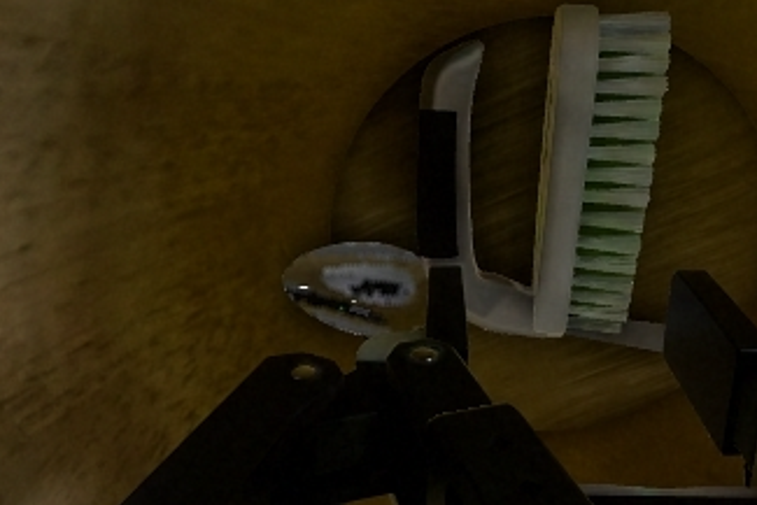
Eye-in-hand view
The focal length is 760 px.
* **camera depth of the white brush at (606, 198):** 0.219 meters.
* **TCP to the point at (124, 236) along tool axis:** 0.019 meters.
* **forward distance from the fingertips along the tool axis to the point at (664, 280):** 0.094 meters.
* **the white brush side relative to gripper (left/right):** Right.
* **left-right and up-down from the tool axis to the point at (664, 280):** 0.054 meters to the right, then 0.035 meters down.
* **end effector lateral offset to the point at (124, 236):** 0.103 meters to the left.
